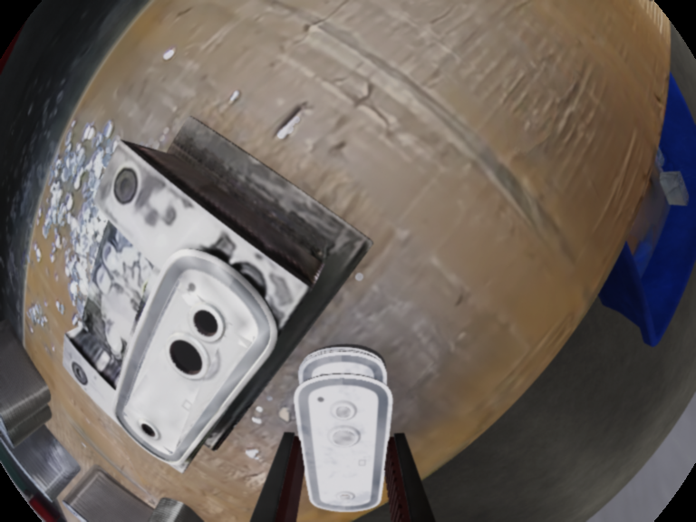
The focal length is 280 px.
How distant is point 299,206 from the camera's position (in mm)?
98

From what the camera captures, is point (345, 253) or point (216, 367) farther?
point (345, 253)

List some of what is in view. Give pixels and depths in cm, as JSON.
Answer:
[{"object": "metal block", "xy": [181, 323], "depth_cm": 6.6}, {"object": "white plate", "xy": [362, 460], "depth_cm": 10.2}]

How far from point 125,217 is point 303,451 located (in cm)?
11.3

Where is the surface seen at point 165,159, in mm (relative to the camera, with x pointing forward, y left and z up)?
(78, 64, 35)

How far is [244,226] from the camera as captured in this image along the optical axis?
0.248ft

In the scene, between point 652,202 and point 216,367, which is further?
point 652,202

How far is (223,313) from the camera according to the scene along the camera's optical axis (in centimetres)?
6.6

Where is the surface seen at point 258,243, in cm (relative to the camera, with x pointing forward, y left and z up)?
(7.1, 2.4, 0.5)

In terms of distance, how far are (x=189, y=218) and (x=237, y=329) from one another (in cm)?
3.2

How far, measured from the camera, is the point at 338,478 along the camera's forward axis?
10.4 cm

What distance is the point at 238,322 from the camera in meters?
0.066

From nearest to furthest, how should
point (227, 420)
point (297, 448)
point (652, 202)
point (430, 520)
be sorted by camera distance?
point (430, 520)
point (297, 448)
point (227, 420)
point (652, 202)

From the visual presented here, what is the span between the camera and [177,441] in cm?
7.5

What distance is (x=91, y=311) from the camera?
82mm

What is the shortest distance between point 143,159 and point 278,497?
0.114 meters

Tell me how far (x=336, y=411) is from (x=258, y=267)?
0.214 ft

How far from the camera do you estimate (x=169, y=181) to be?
63 mm
